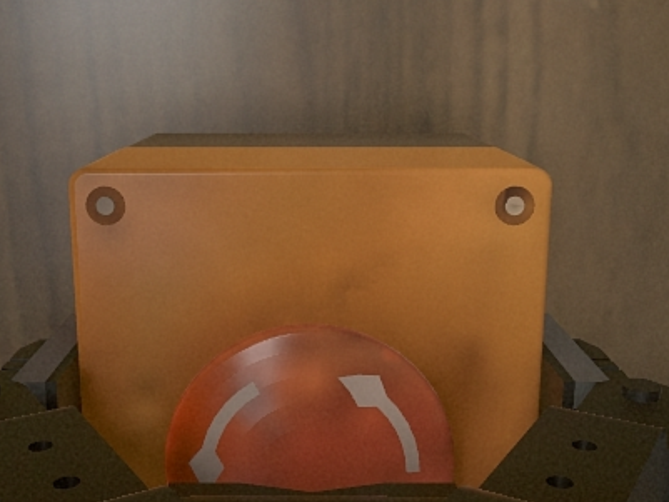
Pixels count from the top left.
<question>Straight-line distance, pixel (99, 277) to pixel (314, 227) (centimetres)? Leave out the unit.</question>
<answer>3</answer>
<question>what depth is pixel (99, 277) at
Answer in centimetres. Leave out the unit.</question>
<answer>13</answer>
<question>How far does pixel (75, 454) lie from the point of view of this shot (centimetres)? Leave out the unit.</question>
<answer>9</answer>
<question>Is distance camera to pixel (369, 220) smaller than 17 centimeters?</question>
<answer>Yes</answer>
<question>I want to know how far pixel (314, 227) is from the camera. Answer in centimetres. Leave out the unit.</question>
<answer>13</answer>
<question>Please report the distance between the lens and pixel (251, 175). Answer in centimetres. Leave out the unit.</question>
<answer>13</answer>
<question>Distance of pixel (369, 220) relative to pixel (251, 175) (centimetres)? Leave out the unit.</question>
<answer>2</answer>
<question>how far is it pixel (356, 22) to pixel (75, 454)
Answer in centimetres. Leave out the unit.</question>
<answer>12</answer>
